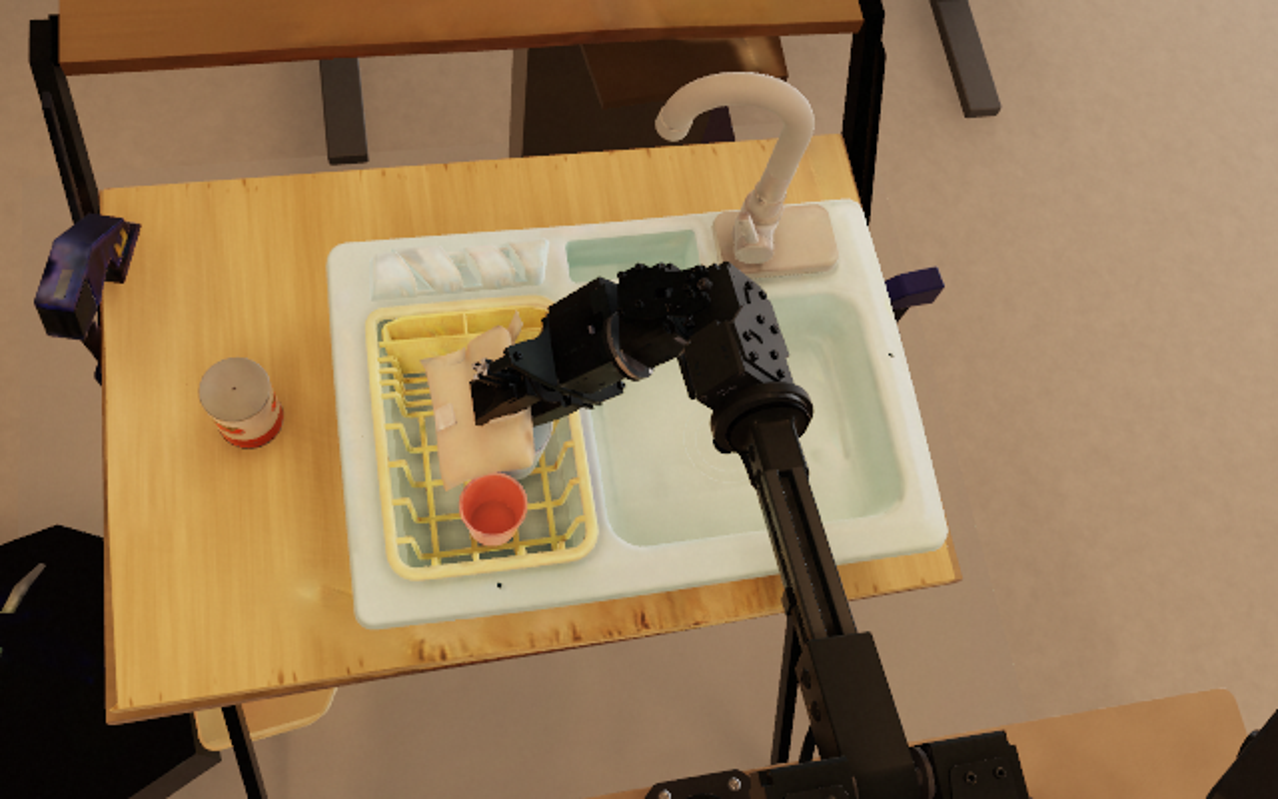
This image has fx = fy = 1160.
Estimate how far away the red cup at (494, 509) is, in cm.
74.4
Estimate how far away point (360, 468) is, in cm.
73.8
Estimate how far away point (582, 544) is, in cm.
73.2
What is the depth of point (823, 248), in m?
0.83
